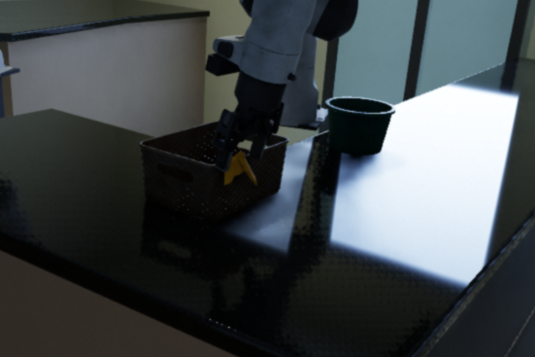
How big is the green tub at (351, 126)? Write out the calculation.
Real size ≈ 13.8 cm
Opposite edges: (328, 126), (388, 126)
Size in the image = 388 − 328 = 60 px
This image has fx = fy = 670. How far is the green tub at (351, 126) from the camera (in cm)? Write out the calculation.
Distance from the camera = focal length × real size ÷ size in the image = 670 × 13.8 ÷ 60 = 154.1 cm
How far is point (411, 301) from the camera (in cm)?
93.9
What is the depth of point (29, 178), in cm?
127.3
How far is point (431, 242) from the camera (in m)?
1.131
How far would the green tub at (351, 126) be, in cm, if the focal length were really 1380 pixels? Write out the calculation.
Distance from the camera = focal length × real size ÷ size in the image = 1380 × 13.8 ÷ 60 = 317.4 cm
